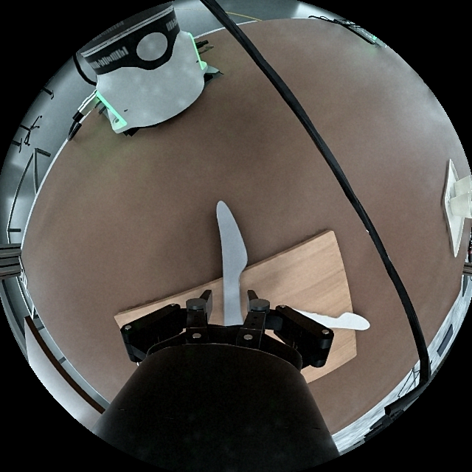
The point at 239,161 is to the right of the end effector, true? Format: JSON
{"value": true}
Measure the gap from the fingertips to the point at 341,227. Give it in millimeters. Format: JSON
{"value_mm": 173}
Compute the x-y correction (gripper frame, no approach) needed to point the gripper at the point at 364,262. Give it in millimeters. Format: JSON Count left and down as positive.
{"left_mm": -201, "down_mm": -28}
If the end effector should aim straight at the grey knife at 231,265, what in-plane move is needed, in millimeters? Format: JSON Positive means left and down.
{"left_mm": -3, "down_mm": -38}
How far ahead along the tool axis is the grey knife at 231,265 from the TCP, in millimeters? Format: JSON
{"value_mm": 5}
